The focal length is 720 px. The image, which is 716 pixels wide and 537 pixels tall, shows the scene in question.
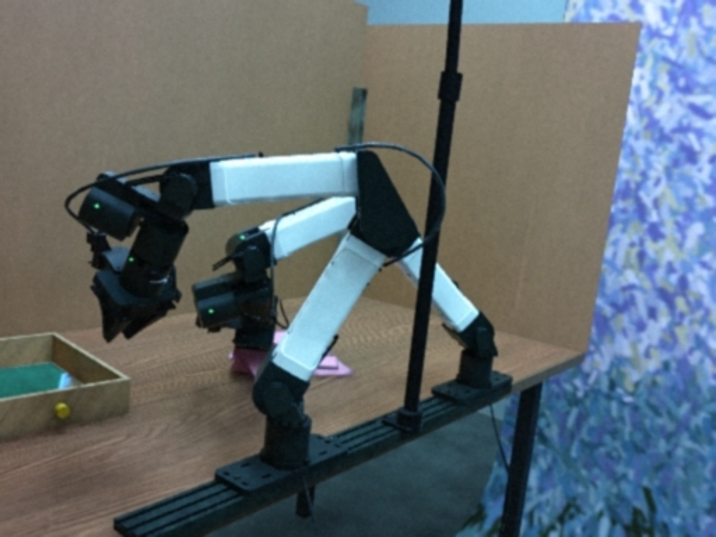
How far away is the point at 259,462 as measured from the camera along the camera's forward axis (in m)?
0.965

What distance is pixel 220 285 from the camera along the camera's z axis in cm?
113.8

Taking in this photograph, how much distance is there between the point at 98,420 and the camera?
3.616 feet

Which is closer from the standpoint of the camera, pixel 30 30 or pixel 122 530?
pixel 122 530

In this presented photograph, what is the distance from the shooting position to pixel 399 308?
2090 millimetres

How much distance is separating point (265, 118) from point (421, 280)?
916 mm

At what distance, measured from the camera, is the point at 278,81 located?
1.878 meters

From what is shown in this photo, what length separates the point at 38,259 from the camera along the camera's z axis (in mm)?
1452

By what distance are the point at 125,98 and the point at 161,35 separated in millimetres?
167

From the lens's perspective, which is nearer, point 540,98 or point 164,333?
point 164,333

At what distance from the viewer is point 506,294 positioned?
6.293 feet

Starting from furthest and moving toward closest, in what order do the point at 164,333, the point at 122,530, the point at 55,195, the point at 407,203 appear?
1. the point at 407,203
2. the point at 164,333
3. the point at 55,195
4. the point at 122,530

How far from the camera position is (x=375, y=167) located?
87.3 centimetres

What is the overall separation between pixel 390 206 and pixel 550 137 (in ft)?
3.492

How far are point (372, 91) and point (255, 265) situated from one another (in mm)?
1139

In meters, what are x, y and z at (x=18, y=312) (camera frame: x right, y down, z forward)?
(-0.682, 0.089, 1.441)

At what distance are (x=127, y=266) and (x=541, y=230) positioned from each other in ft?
3.972

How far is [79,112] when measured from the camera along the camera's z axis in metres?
1.461

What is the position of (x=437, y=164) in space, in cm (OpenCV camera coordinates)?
(12.0, -15.8, 108.8)

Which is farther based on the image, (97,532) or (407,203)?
(407,203)

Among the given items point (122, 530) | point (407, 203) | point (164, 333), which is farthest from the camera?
point (407, 203)

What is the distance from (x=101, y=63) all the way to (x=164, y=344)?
1.958 feet

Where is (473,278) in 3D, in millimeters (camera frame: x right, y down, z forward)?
(317, 29, 1973)
